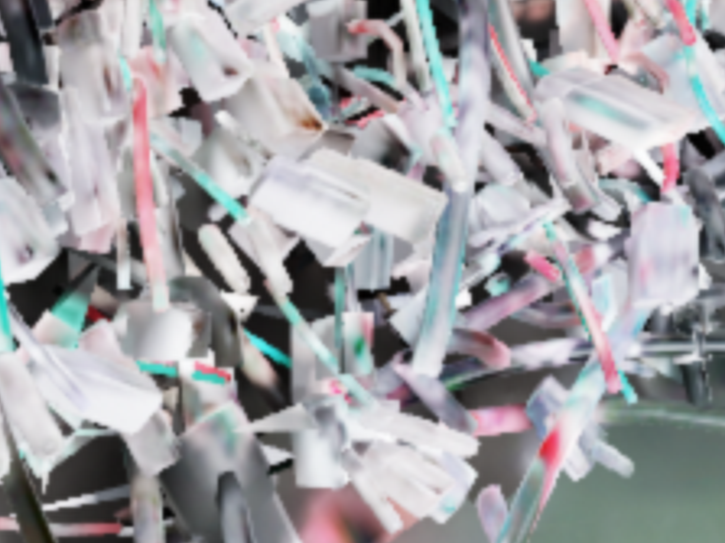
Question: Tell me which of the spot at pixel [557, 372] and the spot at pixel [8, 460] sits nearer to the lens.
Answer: the spot at pixel [8, 460]

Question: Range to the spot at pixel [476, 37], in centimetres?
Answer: about 29.6 centimeters

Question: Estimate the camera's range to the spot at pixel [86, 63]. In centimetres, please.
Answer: about 28.4 centimeters

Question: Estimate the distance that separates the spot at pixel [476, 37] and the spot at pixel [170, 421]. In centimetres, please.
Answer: about 11.5 centimeters

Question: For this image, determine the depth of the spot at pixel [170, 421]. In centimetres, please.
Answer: about 32.6 centimeters

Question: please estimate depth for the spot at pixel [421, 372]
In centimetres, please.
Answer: about 30.8 centimeters

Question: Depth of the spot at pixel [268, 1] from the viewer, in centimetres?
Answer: about 28.6 centimeters

